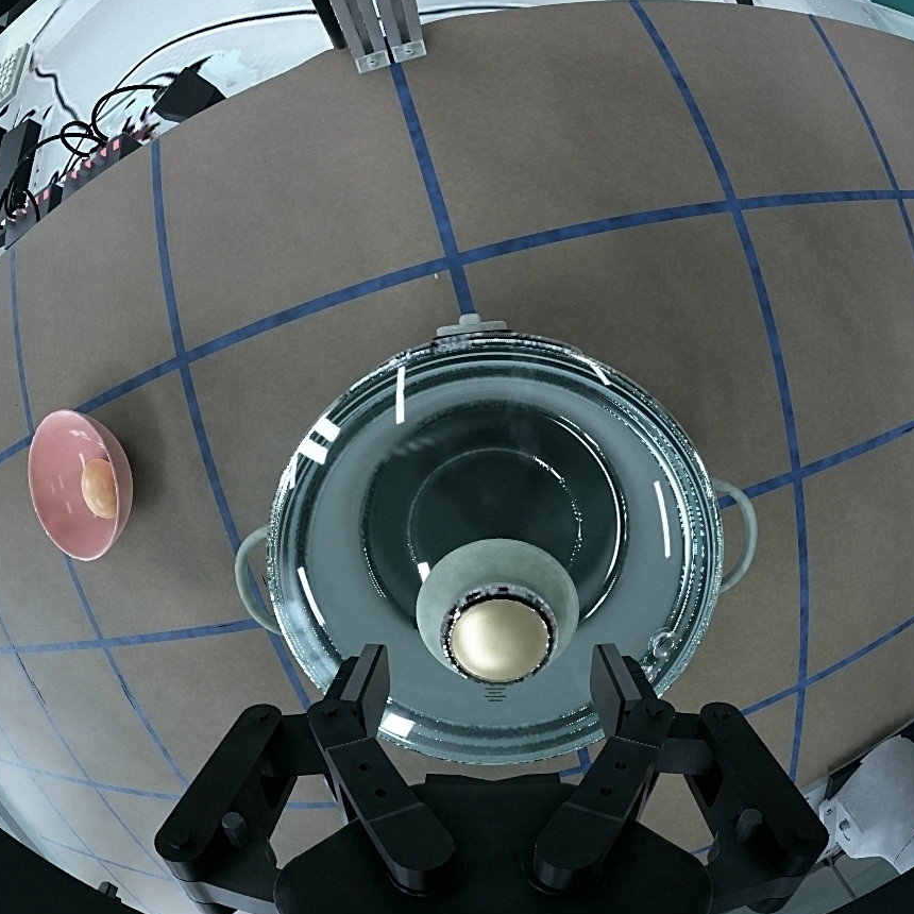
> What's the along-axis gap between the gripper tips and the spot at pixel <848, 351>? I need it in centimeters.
roughly 20.8 cm
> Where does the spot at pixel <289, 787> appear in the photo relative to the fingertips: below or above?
below
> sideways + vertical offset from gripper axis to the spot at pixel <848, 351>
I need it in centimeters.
33.3 cm right, then 14.2 cm up
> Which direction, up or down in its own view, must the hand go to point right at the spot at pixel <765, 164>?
up
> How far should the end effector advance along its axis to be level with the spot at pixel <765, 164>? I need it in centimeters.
roughly 20.7 cm
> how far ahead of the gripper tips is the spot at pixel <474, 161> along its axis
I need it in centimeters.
roughly 20.8 cm
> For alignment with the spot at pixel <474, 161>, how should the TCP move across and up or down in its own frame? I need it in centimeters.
1.0 cm left, then 28.0 cm up
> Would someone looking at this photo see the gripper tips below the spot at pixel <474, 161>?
yes
